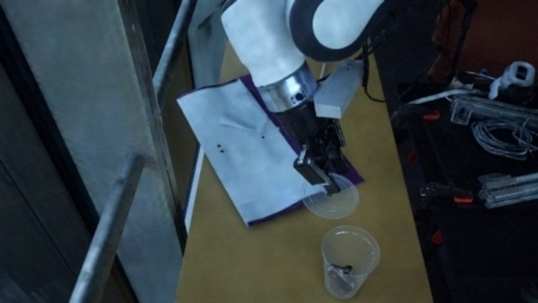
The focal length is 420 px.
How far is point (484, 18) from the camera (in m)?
1.879
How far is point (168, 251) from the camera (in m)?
0.988
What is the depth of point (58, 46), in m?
0.601
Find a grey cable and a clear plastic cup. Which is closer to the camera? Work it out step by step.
Grey cable: pixel (523, 130), depth ≈ 101.8 cm
Clear plastic cup: pixel (340, 252), depth ≈ 76.7 cm
Compare the depths: 76.7 < 101.8
Answer: clear plastic cup
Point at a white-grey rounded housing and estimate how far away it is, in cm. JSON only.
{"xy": [514, 83], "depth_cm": 108.1}
